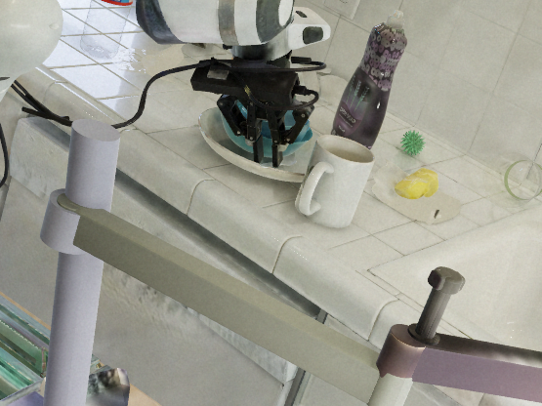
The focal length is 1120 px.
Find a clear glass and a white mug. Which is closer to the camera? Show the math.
Clear glass: at (522, 174), depth ≈ 183.1 cm
White mug: at (350, 170), depth ≈ 145.8 cm
Comparison: 145.8 < 183.1
Answer: white mug
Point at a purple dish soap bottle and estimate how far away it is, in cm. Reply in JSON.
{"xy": [353, 124], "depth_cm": 172.9}
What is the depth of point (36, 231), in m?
1.727
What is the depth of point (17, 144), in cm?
170.9
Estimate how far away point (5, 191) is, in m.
1.779
